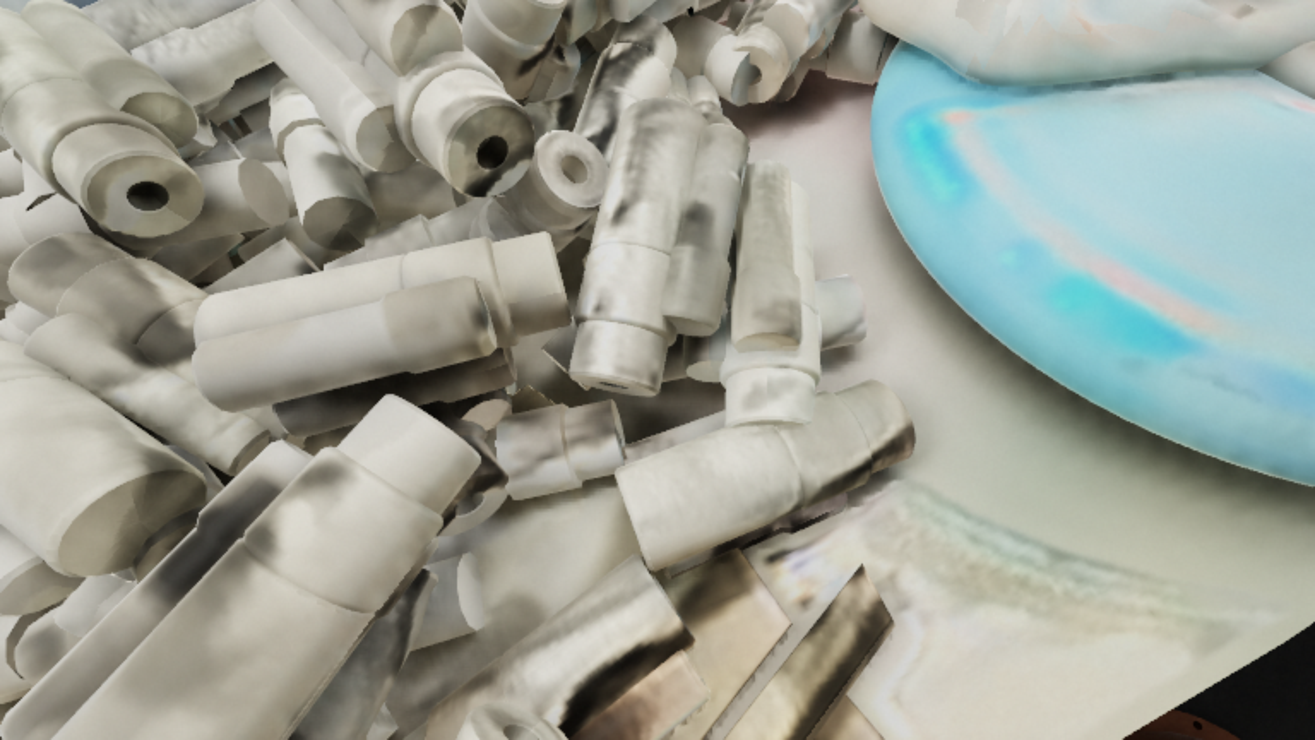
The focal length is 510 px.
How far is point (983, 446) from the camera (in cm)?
11.7
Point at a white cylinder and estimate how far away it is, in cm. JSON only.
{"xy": [252, 602], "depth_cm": 6.4}
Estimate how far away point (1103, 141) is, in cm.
11.6
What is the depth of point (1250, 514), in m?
0.104
